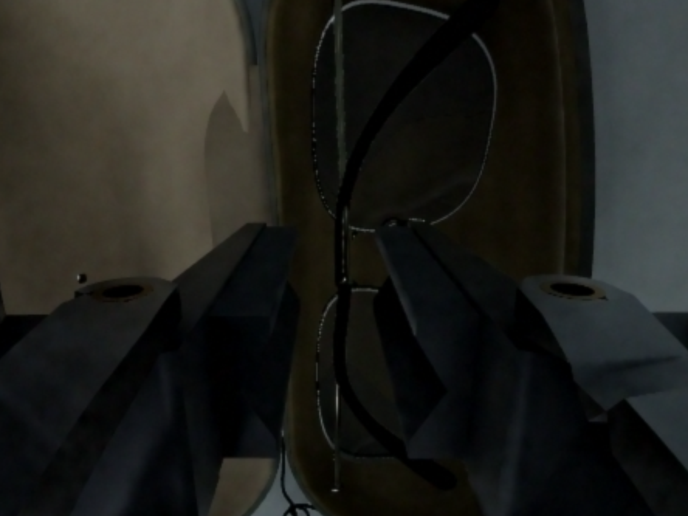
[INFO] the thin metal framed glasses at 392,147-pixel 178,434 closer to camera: pixel 178,434
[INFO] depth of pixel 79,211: 5 inches
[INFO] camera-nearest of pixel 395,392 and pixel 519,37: pixel 395,392
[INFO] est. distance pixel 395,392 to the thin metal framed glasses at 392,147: 3 inches
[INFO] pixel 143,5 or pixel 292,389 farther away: pixel 292,389
